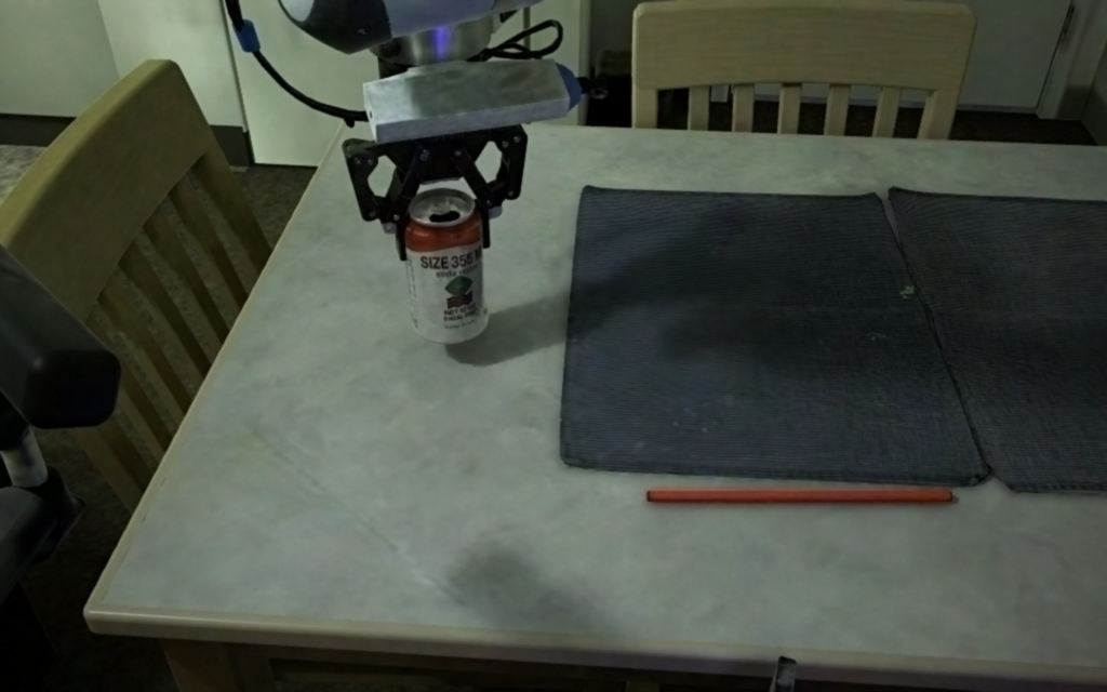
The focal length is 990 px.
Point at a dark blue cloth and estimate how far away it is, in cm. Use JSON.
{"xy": [769, 338], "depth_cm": 89.9}
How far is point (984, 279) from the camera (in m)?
0.975
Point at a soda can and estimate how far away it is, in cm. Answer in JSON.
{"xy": [432, 261], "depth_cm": 79.1}
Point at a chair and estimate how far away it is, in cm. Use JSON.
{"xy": [105, 197], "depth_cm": 90.6}
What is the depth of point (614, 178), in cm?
113.2
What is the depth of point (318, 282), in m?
0.967
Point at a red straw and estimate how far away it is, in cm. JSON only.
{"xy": [655, 494], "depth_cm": 74.1}
